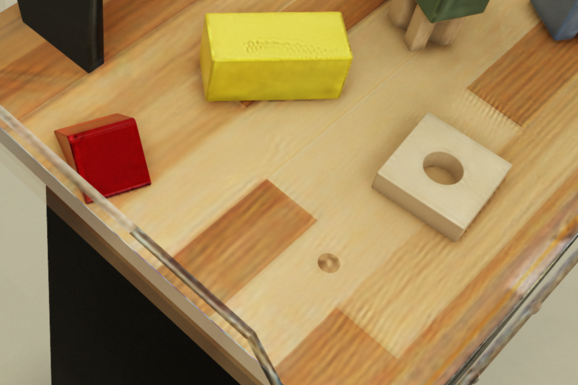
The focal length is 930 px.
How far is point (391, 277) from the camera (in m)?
0.370
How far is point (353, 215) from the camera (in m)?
0.385
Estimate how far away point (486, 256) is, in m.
0.379
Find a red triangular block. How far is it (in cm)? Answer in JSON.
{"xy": [111, 166], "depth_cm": 37.6}
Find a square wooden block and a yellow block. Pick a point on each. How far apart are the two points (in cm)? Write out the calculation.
Square wooden block: at (428, 145), depth ≈ 39.4 cm
Yellow block: at (276, 44), depth ≈ 39.6 cm
Offset in the image plane ≈ 7.7 cm
Depth offset = 39.6 - 39.4 = 0.2 cm
Total distance = sqrt(offset in the image plane^2 + depth offset^2) = sqrt(7.7^2 + 0.2^2) = 7.7 cm
